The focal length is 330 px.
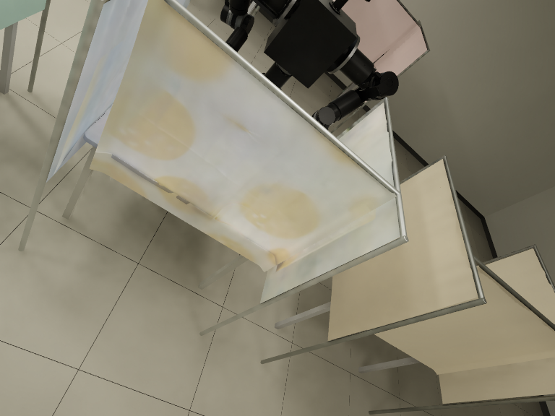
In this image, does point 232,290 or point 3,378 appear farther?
point 232,290

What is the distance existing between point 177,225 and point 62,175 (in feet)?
2.37

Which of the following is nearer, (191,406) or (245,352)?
(191,406)

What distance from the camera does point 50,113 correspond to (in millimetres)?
2056

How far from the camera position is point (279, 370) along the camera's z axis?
221.0 cm

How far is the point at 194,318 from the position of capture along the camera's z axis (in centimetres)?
201.2

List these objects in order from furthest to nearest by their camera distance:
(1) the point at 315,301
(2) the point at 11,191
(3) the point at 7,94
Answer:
1. (1) the point at 315,301
2. (3) the point at 7,94
3. (2) the point at 11,191

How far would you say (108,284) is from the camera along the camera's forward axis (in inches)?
70.92

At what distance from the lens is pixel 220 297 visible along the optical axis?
219.3cm

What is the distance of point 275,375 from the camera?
2.18m

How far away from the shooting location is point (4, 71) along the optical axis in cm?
181.3

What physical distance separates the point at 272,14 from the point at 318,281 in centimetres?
121.9

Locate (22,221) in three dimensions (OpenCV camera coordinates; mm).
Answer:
(-1295, 68, 1692)

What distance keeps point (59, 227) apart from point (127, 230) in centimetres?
34.8

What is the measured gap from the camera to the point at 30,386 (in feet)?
4.67

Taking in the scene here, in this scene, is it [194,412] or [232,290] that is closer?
[194,412]

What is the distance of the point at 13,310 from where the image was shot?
1.50 m

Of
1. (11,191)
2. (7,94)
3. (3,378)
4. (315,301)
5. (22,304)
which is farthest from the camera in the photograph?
(315,301)

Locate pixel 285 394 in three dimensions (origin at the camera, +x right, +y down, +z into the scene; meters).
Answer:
(0.049, 1.209, 2.154)

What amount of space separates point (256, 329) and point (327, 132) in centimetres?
161.3

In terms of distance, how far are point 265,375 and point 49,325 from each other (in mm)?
1259

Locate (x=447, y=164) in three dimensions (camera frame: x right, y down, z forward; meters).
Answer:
(0.915, -0.235, 1.789)

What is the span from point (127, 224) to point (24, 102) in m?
0.94
